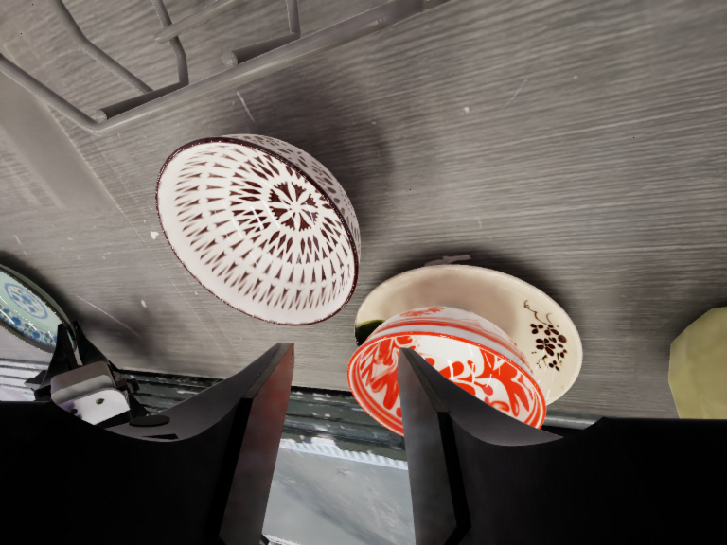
How far does point (396, 334) lie from the point of view of this shot?
1) 19.6 cm
2) 10.3 cm
3) 2.8 cm
4) 5.4 cm
1)
Compute the norm of the vector from the grey dish rack @ (125, 115) to the white patterned bowl @ (292, 223).
1) 6.4 cm
2) 12.4 cm
2)
Which has the larger depth value, the grey dish rack @ (125, 115) or the white patterned bowl @ (292, 223)?
1) the white patterned bowl
2) the grey dish rack
1)
Depth of point (682, 96) from the viewer?
1) 45.9 cm
2) 79.5 cm
3) 26.5 cm
4) 15.3 cm
4)
Point (497, 372) — depth?
1) 98.3 cm
2) 12.2 cm
3) 49.0 cm
4) 24.4 cm
4)
How far from the camera would you say point (649, 261) is?
1) 58.4 cm
2) 19.9 cm
3) 34.1 cm
4) 11.6 cm
2)
